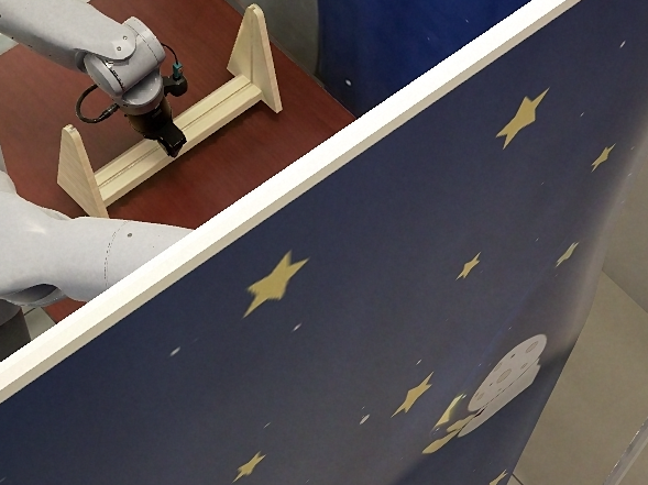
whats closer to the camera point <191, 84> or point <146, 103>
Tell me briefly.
Between point <191, 84> and point <146, 103>, the one more in the foreground is point <146, 103>.

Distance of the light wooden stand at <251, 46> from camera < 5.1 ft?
no

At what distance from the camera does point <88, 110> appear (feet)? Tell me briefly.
The camera is separated from point <88, 110> by 7.1 ft.

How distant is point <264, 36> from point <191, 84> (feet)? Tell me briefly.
distance from point <191, 84> to point <264, 36> is roughly 0.7 ft

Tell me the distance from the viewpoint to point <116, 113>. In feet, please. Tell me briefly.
The z-distance from the camera to point <116, 113> is 7.1 ft.

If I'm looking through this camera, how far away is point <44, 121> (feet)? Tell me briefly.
The camera sees point <44, 121> at a depth of 7.0 ft.

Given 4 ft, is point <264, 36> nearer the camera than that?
no

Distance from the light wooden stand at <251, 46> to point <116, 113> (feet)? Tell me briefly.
Measured point to point, point <116, 113> and the light wooden stand at <251, 46> are 0.9 ft apart.

